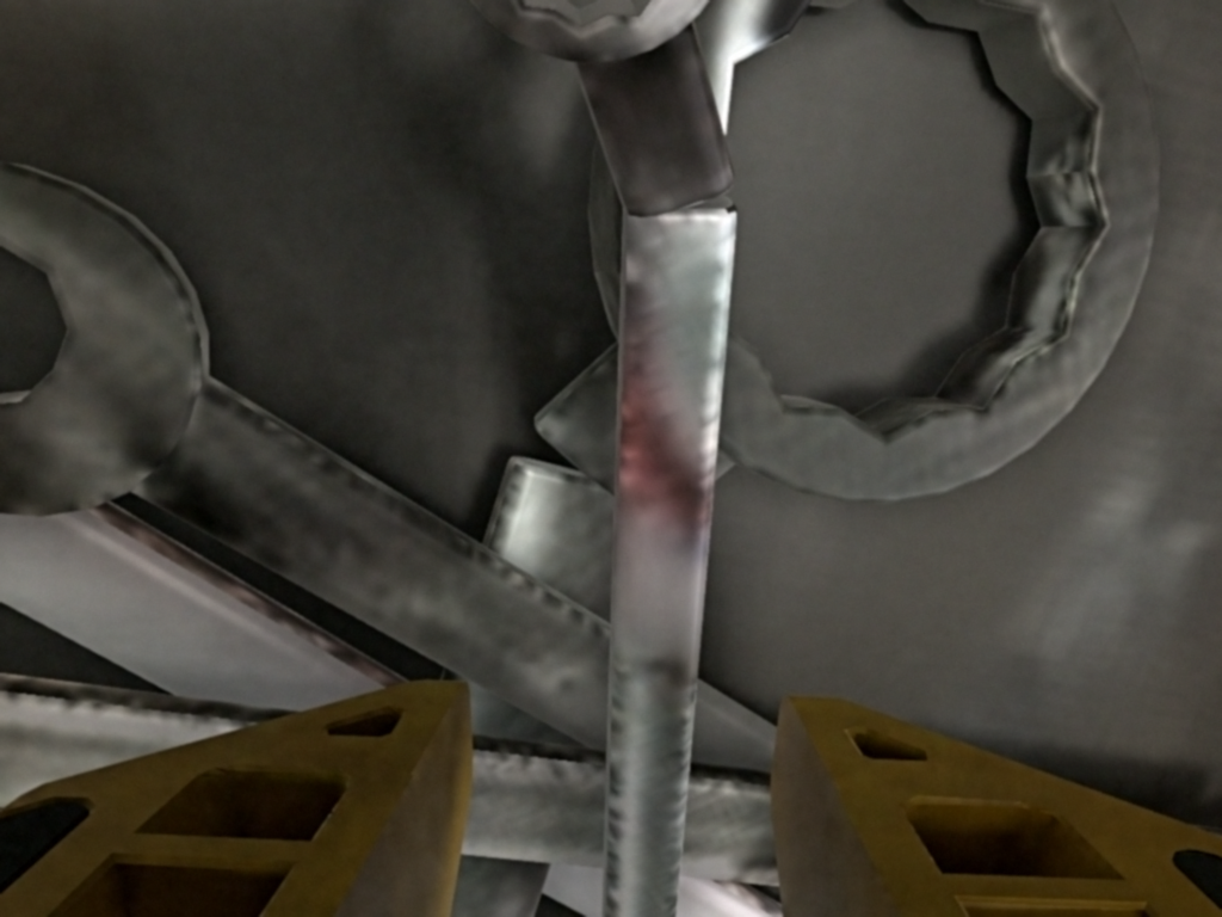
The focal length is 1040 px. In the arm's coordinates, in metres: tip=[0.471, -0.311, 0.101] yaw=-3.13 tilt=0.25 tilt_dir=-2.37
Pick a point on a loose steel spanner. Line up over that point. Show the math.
Loose steel spanner: at (839, 461)
Where the gripper would land: (578, 592)
Error right in the image ≈ 0.027 m
Error up in the image ≈ 0.020 m
Image right, in the arm's axes = (cos(yaw), sin(yaw)) = (cos(-3.13), sin(-3.13)) = (-1.000, -0.012)
Image up, in the arm's axes = (-sin(yaw), cos(yaw)) = (0.012, -1.000)
Move = error right · image right + error up · image up = 0.027 · (-1.000, -0.012) + 0.020 · (0.012, -1.000) = (-0.027, -0.020) m
New position = tip + move = (0.471, -0.311) + (-0.027, -0.020) = (0.444, -0.331) m
Distance to move = √((-0.027)² + (-0.020)²) = 0.034 m
Lined up before the move (within 0.02 m)? 0.034 ≥ 0.02, so no
